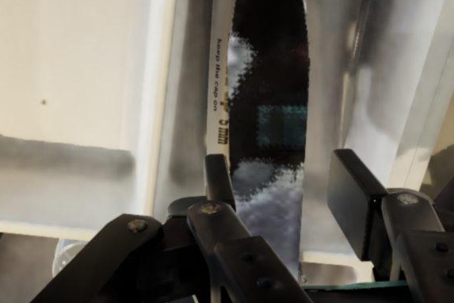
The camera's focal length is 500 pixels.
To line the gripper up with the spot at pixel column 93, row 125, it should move 7 centimeters left and 0 centimeters up.
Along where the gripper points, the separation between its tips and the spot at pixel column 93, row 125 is 6 centimeters.
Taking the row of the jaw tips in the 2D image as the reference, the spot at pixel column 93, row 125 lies above it.
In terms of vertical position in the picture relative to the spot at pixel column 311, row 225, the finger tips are further up.
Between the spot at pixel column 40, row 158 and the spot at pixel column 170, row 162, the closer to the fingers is the spot at pixel column 170, row 162.
